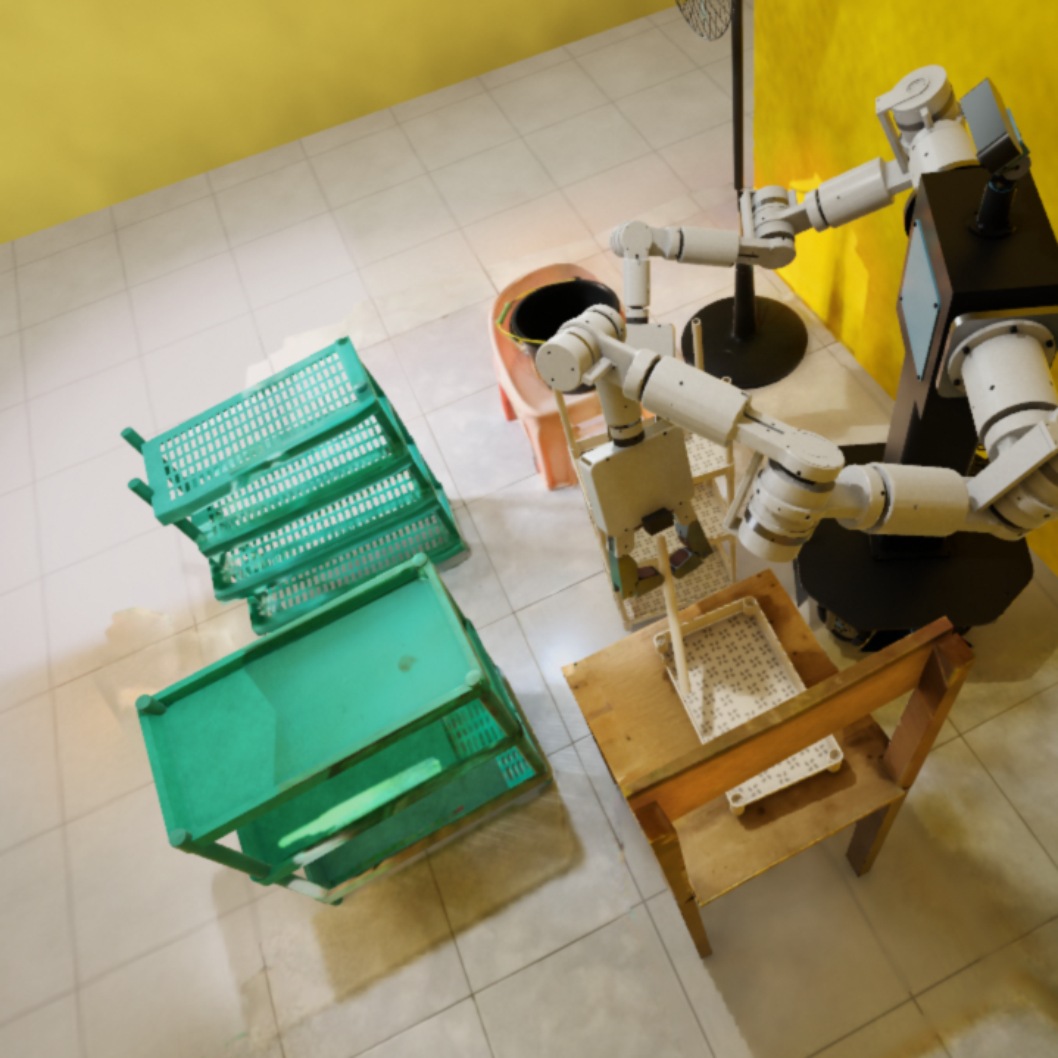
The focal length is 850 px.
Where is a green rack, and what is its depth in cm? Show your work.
Pixel: (375, 730)
Edges: (168, 836), (499, 666)
Size in pixels = √((499 - 168)² + (836 - 666)²) = 372 px
True size ≈ 67.3 cm
Distance from the camera = focal length × true size / size in pixels = 850 × 67.3 / 372 = 153.8 cm
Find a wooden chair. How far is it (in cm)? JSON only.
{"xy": [749, 843], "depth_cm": 130.3}
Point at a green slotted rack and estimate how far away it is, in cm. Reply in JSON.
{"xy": [177, 509], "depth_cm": 181.3}
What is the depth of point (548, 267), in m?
2.290
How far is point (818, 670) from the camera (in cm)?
143.7
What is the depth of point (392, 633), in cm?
160.8
